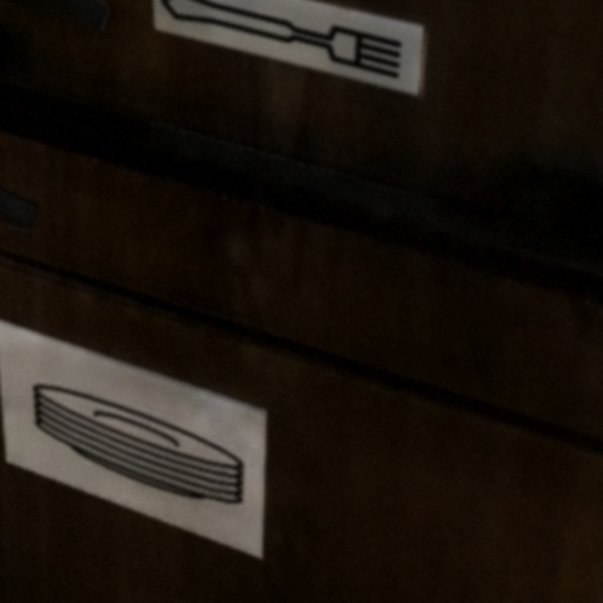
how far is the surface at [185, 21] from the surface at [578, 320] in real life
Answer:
About 126 mm, straight-line.
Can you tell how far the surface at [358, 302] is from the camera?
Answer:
Close to 453 mm.
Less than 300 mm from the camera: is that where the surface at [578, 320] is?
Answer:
No
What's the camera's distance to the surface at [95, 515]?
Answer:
Estimated at 558 mm.
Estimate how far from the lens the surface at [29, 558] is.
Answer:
Somewhere near 588 mm.
